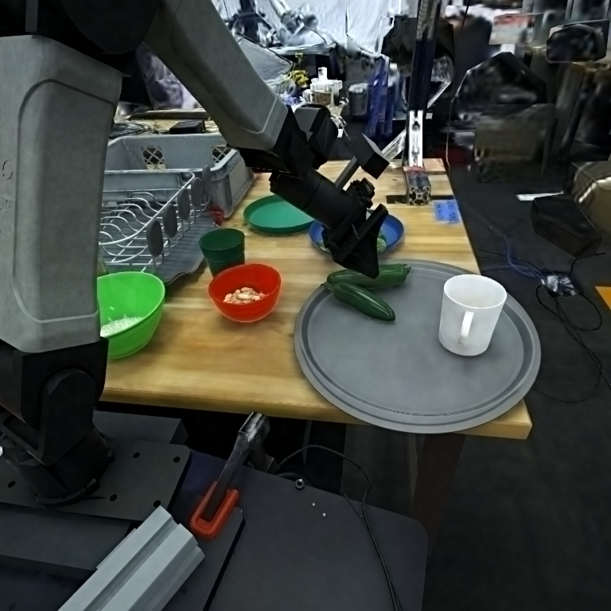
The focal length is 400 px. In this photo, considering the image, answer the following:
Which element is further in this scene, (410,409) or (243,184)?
(243,184)

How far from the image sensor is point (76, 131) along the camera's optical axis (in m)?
0.26

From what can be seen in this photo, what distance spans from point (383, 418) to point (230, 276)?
0.34 meters

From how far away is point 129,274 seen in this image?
618mm

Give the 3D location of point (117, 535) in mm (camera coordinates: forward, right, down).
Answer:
(321, -153, 186)

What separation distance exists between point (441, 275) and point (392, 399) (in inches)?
10.98

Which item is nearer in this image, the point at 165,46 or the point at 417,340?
the point at 165,46

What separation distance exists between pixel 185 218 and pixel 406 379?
1.561 feet

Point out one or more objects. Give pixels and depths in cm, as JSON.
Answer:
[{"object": "white mug", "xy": [482, 303], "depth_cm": 53.0}, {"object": "dark green vegetable", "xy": [349, 293], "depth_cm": 60.0}, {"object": "red bowl", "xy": [263, 284], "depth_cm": 64.8}, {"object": "bright green bowl", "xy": [116, 304], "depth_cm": 62.5}]

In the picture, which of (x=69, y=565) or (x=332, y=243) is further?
(x=332, y=243)

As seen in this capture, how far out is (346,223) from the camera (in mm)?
546

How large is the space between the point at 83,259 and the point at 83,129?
89mm

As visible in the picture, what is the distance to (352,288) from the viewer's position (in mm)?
601

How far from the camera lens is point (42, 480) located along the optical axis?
1.026ft

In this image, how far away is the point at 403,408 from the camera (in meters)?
0.46

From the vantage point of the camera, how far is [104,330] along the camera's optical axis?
59.8 cm

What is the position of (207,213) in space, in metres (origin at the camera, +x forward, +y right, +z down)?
(0.875, -0.217, -0.203)

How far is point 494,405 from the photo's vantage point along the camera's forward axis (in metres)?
0.44
